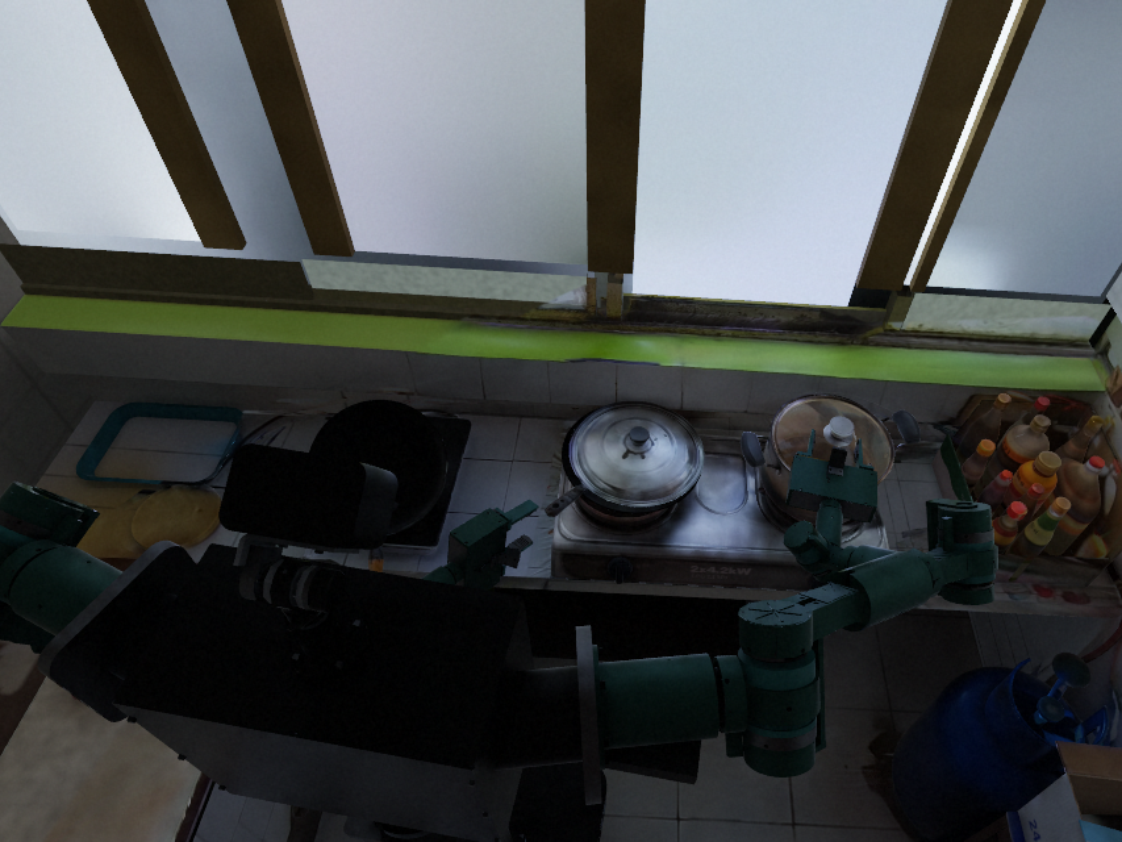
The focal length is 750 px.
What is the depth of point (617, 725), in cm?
71.8
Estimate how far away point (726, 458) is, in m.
1.719
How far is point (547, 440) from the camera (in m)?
1.833
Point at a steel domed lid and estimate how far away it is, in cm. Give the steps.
Location: (622, 458)
Opposite edges: (569, 454), (703, 454)
Size in pixels = 703 - 569 = 134 px
Physical size ~ 28.7 cm
Depth = focal length * physical size / size in pixels = 750 * 28.7 / 134 = 160.6 cm
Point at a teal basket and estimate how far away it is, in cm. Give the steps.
Location: (141, 411)
Opposite edges: (93, 440), (231, 447)
Size in pixels = sqrt((231 - 93)**2 + (447 - 440)**2) = 138 px
Physical size ~ 32.3 cm
Depth = focal length * physical size / size in pixels = 750 * 32.3 / 138 = 175.5 cm
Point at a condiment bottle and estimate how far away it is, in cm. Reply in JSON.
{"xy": [1048, 524], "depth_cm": 148.4}
